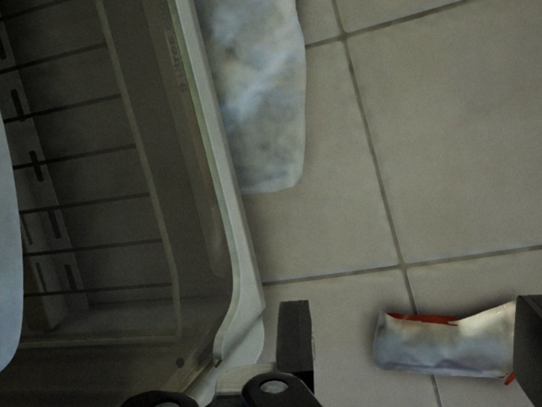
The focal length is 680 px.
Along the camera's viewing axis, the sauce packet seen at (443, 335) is 32.2 cm out.
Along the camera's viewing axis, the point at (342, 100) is 31.5 cm out.
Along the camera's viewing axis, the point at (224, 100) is 32.3 cm out.
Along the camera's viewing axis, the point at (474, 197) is 30.6 cm out.
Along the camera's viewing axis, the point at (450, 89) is 29.6 cm out.
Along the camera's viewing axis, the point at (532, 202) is 29.7 cm out.
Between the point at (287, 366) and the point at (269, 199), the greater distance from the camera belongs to the point at (269, 199).
